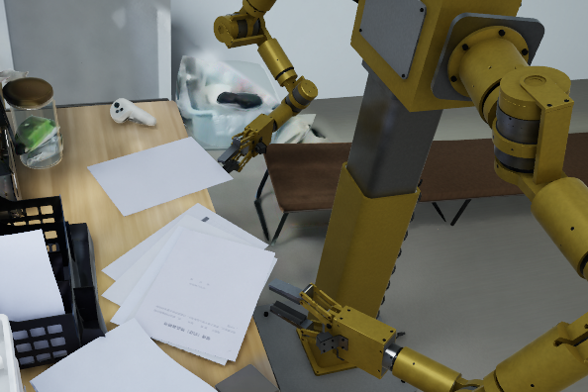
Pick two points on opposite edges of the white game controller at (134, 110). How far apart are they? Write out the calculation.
Actual size ≈ 10.9 cm
Edges: (109, 109), (148, 112)
Apparent size = √((148 - 109)² + (112 - 109)²) = 39 px
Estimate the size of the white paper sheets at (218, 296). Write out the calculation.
Actual size ≈ 21.1 cm
Edges: (158, 274), (254, 310)
Apparent size = √((254 - 158)² + (310 - 274)²) = 103 px
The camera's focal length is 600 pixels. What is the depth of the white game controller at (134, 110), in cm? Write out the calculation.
Depth = focal length · actual size / apparent size = 600 · 10.9 / 39 = 167.7 cm
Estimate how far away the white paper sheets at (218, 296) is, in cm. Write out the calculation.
Depth = focal length · actual size / apparent size = 600 · 21.1 / 103 = 122.9 cm
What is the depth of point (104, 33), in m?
2.54
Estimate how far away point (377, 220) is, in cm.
152.4
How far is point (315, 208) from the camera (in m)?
2.27
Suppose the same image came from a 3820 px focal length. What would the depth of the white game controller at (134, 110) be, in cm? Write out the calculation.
Depth = focal length · actual size / apparent size = 3820 · 10.9 / 39 = 1067.6 cm
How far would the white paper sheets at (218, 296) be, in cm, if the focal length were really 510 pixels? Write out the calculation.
Depth = focal length · actual size / apparent size = 510 · 21.1 / 103 = 104.5 cm
